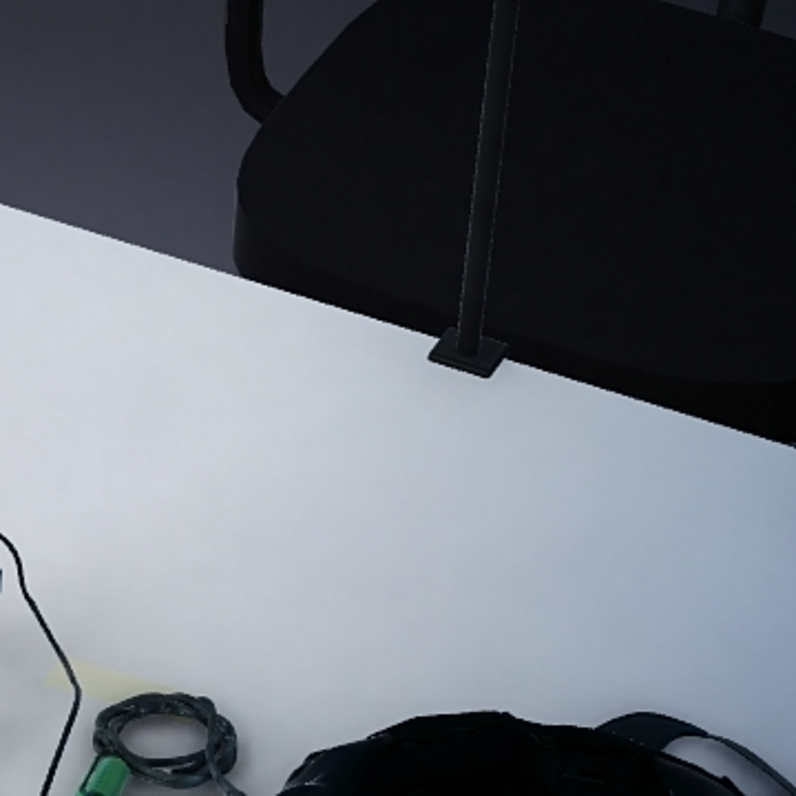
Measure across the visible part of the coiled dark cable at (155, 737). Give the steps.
Real size ≈ 7.8 cm
Edge pixels: (93, 730), (238, 748)
Apparent size = sqrt((238 - 93)^2 + (748 - 730)^2) = 146 px
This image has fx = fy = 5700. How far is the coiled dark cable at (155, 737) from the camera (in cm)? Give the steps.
Depth = focal length * real size / apparent size = 5700 * 7.8 / 146 = 304.5 cm
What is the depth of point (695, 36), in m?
4.181
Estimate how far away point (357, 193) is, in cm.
398.6
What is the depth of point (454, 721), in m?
2.990
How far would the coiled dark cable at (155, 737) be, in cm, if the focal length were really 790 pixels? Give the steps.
Depth = focal length * real size / apparent size = 790 * 7.8 / 146 = 42.2 cm
